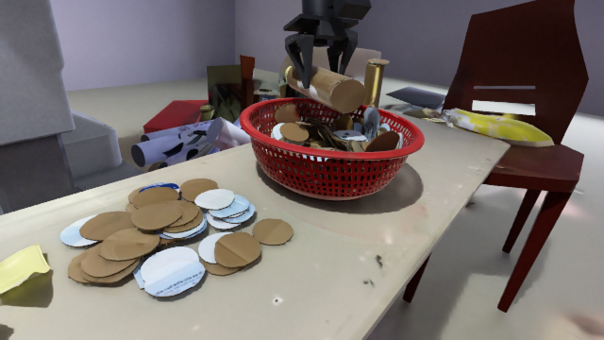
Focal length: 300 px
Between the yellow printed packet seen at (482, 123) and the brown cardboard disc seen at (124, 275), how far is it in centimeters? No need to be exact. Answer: 90cm
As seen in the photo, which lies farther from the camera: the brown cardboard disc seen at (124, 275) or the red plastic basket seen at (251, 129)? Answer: The red plastic basket
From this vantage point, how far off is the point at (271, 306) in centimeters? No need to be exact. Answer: 29cm
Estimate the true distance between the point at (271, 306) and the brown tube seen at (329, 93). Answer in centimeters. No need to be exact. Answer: 29cm
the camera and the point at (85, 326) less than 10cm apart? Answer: No
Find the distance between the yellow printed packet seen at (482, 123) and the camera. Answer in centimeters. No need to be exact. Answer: 84cm
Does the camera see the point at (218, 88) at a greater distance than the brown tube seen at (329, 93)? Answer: Yes
